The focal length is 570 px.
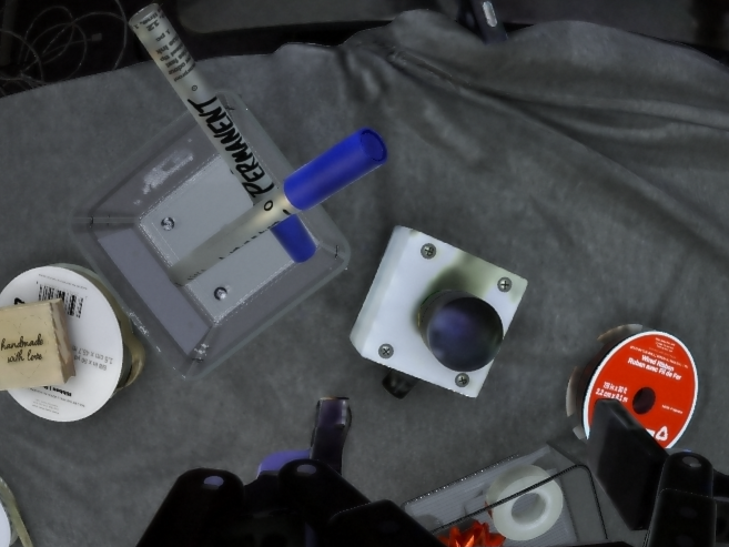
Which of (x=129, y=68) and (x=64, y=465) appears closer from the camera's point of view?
(x=129, y=68)

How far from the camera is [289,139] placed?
34.1 cm

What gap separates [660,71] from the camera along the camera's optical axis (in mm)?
329

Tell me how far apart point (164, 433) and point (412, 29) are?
0.994ft

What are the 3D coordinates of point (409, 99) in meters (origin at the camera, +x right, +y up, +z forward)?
(0.027, 0.106, 0.335)

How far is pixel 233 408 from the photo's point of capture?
0.357 meters

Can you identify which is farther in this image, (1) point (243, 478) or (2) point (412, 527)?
(1) point (243, 478)

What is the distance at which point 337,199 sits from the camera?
0.350 m

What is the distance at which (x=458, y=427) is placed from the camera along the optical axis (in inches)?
14.68

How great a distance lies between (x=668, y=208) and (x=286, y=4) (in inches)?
11.17

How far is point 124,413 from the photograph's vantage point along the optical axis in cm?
35.2

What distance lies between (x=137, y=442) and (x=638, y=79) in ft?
1.353

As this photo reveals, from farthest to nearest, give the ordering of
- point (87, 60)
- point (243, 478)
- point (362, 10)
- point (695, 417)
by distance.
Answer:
point (87, 60) → point (695, 417) → point (243, 478) → point (362, 10)

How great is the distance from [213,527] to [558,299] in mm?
320

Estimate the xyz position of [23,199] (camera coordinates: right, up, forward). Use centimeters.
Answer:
(-22.4, 5.3, 33.1)

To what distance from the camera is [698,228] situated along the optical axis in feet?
1.167

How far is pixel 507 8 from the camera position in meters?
0.346
